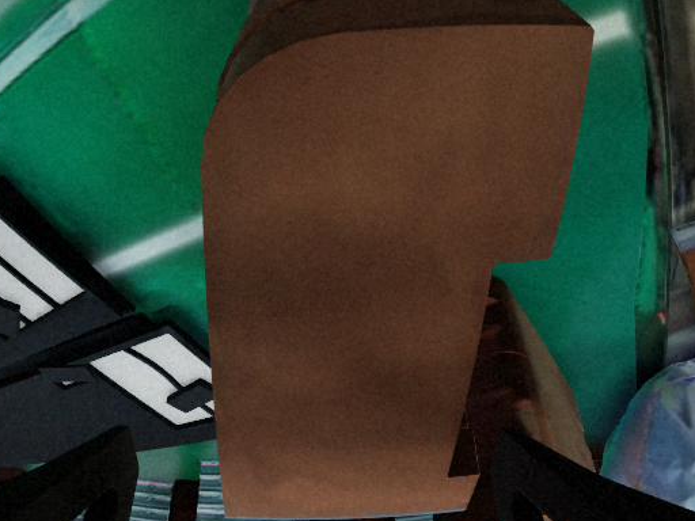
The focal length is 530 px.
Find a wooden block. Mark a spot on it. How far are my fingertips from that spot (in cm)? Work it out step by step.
Where the fingertips would meet: at (315, 455), depth: about 11.1 cm
Wooden block: at (451, 121), depth: about 6.1 cm
Ahead = object depth - fingertip depth = 6.1 - 11.1 = -5.0 cm
Right of the fingertips: about 1.6 cm
Down from the fingertips: about -6.3 cm
Distance = sqrt(ahead^2 + right^2 + down^2) = sqrt((-5.0)^2 + 1.6^2 + (-6.3)^2) = 8.2 cm
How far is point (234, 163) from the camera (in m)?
0.066
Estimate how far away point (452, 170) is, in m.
0.066
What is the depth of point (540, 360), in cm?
25.1
